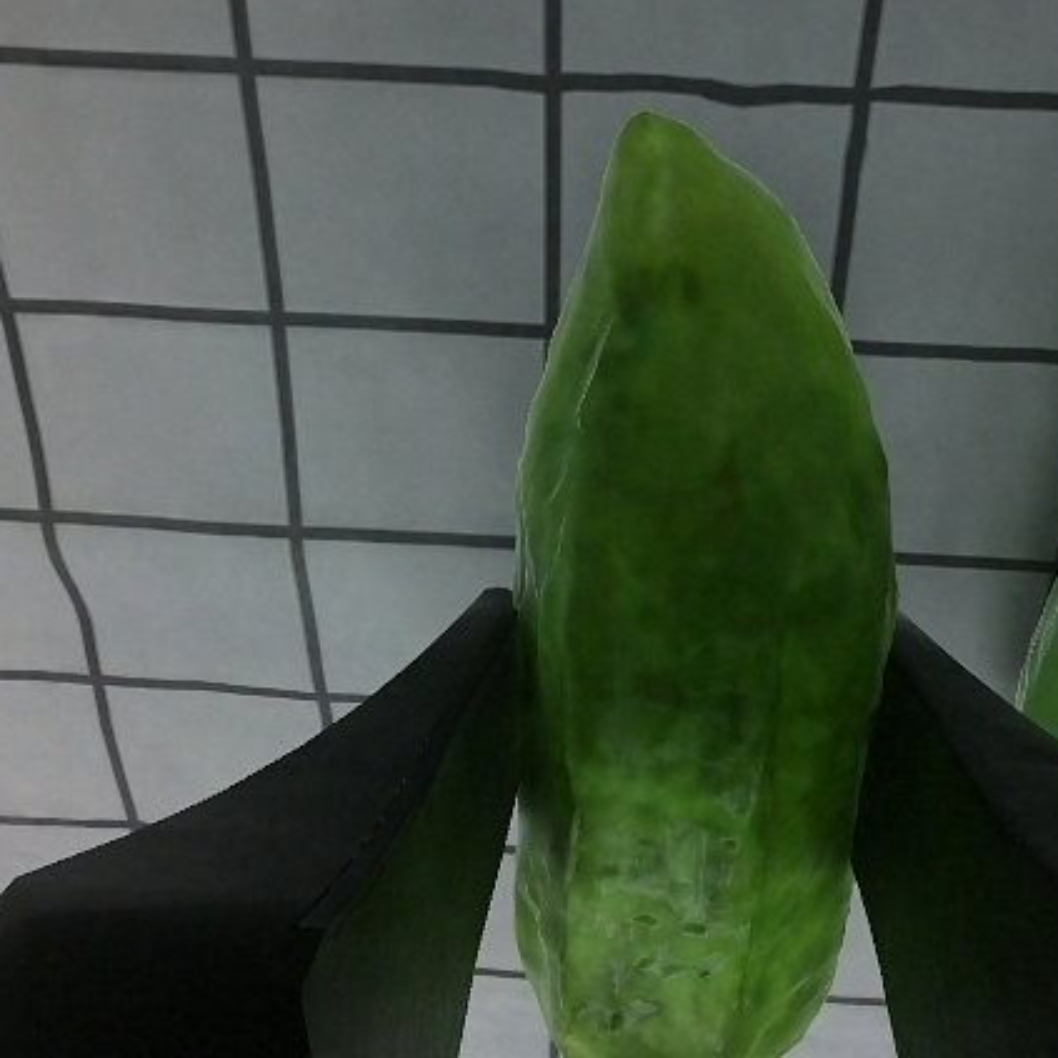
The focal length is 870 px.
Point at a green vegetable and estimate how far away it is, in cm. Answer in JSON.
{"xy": [634, 486], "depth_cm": 7.9}
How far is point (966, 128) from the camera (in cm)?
13.3
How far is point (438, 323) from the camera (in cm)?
14.8
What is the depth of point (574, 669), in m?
0.086
